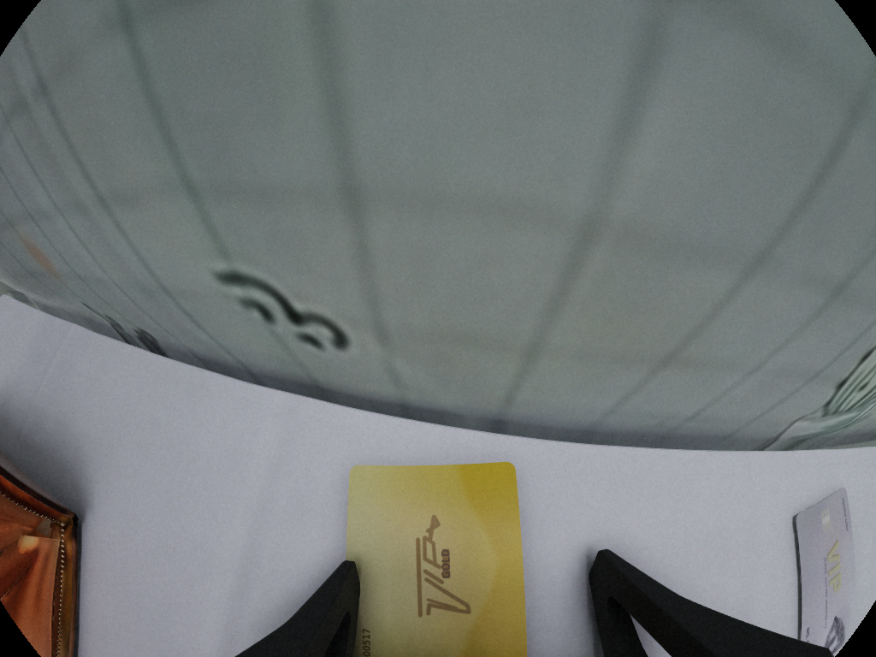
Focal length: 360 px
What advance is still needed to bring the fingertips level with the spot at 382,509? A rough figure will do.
2 centimetres
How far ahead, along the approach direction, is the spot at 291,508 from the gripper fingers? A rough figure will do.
2 centimetres
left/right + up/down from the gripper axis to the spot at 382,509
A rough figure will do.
left by 3 centimetres; up by 1 centimetre
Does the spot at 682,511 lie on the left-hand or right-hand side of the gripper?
right
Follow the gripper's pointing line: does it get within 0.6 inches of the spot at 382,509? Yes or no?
no
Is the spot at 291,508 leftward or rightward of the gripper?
left
